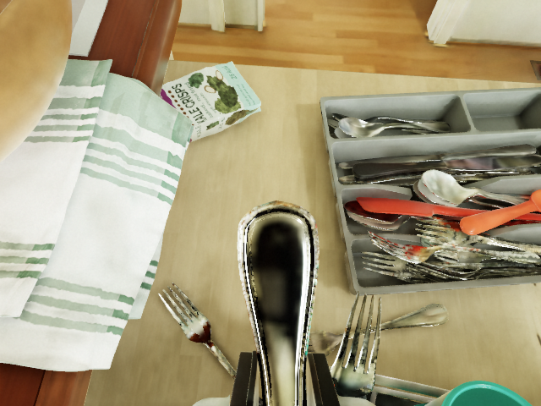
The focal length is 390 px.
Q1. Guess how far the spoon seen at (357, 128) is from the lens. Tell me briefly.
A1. 50.1 cm from the camera.

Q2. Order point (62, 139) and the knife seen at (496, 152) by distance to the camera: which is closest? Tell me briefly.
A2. Point (62, 139) sits closer.

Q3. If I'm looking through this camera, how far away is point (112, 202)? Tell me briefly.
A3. Close to 29.7 cm.

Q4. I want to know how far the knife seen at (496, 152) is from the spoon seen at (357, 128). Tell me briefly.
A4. Best guess: 18.1 cm.

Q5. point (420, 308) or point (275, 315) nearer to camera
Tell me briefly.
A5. Point (275, 315), I think.

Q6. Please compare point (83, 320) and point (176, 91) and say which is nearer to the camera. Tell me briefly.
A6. That's point (83, 320).

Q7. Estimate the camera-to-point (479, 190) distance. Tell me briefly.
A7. The camera is 45.4 cm from point (479, 190).

